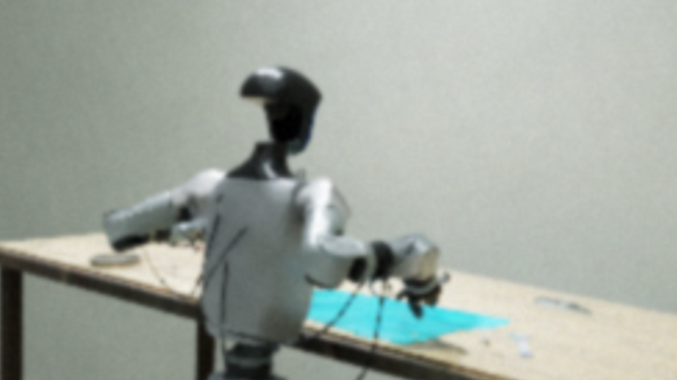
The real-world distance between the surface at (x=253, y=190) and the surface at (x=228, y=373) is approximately 1 ft.
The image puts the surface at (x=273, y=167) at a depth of 7 ft.
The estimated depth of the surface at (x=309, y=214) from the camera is 6 ft.
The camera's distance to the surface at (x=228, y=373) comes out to 7 ft.
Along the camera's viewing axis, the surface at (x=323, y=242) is 6 ft out.
